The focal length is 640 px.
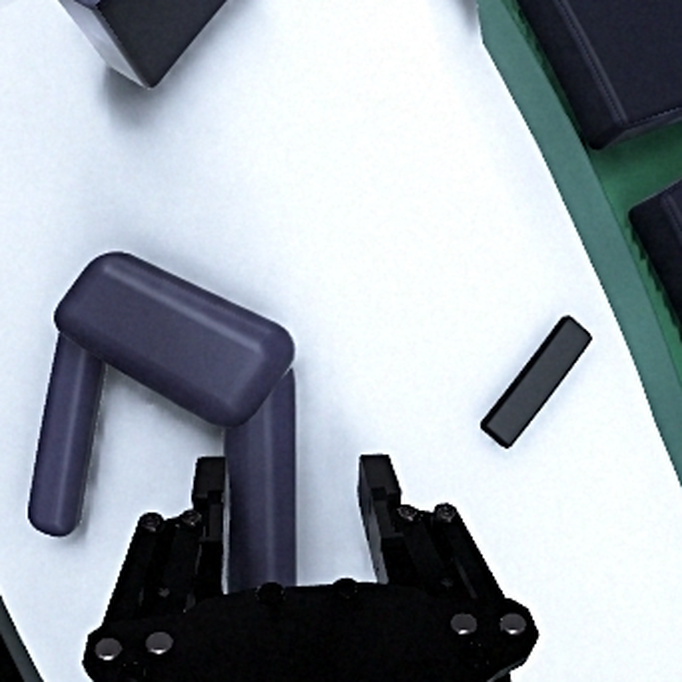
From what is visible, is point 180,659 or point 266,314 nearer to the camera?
point 180,659

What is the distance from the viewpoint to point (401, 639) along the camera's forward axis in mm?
118

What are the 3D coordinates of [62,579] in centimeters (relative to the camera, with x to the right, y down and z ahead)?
(-10.7, 9.6, 22.5)

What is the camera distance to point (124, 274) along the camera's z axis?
0.196 m

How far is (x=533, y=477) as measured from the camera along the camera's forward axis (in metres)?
0.232

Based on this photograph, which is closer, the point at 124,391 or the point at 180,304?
the point at 180,304

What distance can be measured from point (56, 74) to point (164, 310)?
0.121m

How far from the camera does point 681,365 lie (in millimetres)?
240

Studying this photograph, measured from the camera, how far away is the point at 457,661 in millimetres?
113

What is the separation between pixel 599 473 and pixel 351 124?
0.537 feet

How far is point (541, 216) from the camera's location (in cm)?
23.4

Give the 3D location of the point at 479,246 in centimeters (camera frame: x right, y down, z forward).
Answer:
(5.2, -3.4, 23.3)

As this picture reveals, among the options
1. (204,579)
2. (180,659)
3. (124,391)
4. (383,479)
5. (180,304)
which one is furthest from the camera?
(124,391)

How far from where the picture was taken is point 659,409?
23.6 centimetres

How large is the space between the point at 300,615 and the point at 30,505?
0.133 m

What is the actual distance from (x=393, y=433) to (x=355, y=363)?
0.029 m

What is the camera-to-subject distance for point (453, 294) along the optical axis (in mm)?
232
